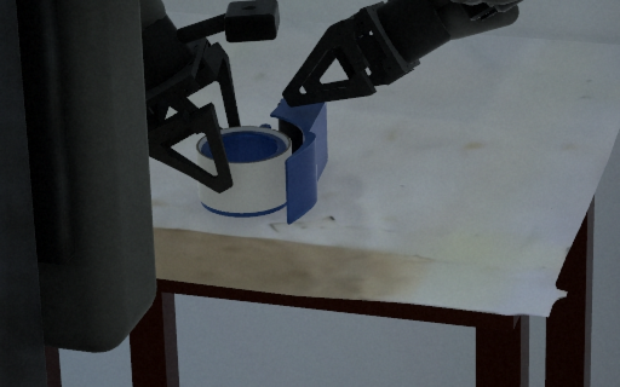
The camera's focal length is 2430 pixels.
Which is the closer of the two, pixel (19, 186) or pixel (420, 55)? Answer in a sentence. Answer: Between pixel (19, 186) and pixel (420, 55), the lens is nearest to pixel (19, 186).
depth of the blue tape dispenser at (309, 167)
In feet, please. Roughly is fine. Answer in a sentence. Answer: From where the picture was taken, the blue tape dispenser at (309, 167) is about 7 ft away.
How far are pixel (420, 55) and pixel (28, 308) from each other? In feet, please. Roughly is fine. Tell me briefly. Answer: Straight-line distance, pixel (420, 55) to pixel (28, 308): 2 ft.
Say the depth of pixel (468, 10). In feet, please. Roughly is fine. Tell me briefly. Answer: The depth at pixel (468, 10) is 7 ft.
